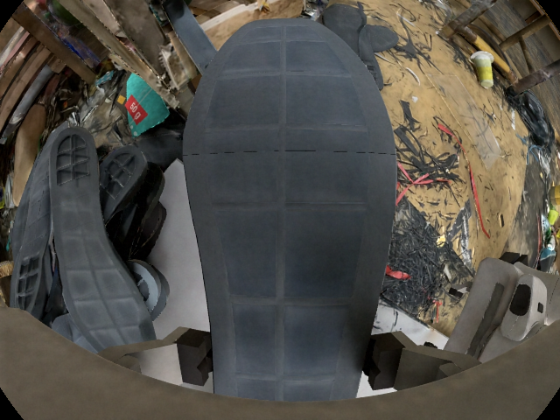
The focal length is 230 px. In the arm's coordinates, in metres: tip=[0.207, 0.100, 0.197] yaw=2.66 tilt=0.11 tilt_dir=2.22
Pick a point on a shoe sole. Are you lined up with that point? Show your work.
Shoe sole: pixel (87, 269)
Spot straight below the gripper: (274, 256)
Error right in the picture ≈ -0.200 m
Error up in the picture ≈ -0.003 m
Picture right, in the arm's axes = (cos(yaw), sin(yaw)) = (cos(2.66), sin(2.66)) = (-0.886, 0.463)
Picture up, in the arm's axes = (-sin(yaw), cos(yaw)) = (-0.463, -0.886)
Move = error right × picture right + error up × picture up = -0.200 × (-0.886, 0.463) + (-0.003) × (-0.463, -0.886) = (0.179, -0.090) m
Target = tip + move = (0.207, 0.100) + (0.179, -0.090) = (0.386, 0.010) m
Length of the move = √(0.179² + (-0.090)²) = 0.200 m
Lined up (within 0.02 m)? 0.200 ≥ 0.02, so no
